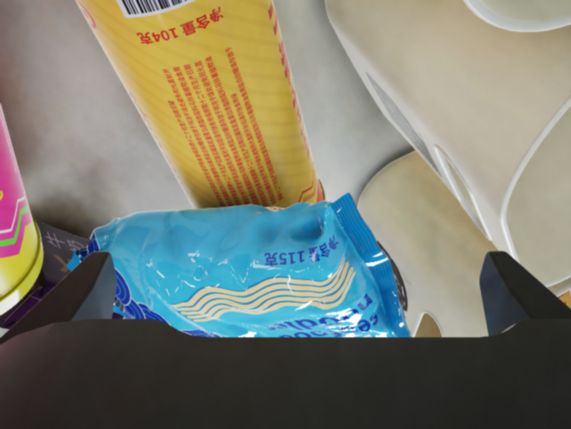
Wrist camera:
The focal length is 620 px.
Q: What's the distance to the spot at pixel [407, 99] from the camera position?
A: 265 millimetres.
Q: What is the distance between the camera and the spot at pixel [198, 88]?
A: 221 millimetres.
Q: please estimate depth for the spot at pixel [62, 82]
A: 268 millimetres.
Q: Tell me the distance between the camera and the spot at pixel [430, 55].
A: 242 millimetres.
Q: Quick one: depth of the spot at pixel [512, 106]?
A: 212 millimetres.
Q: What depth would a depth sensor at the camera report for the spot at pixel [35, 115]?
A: 272 millimetres.
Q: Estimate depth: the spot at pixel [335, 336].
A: 289 millimetres.
